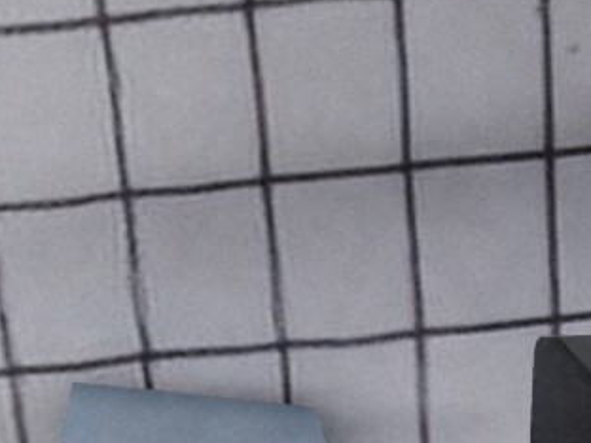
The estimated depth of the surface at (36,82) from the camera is 11.2 inches.
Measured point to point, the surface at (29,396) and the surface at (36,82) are 3.6 inches apart.
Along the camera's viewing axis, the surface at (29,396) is 12.1 inches out.
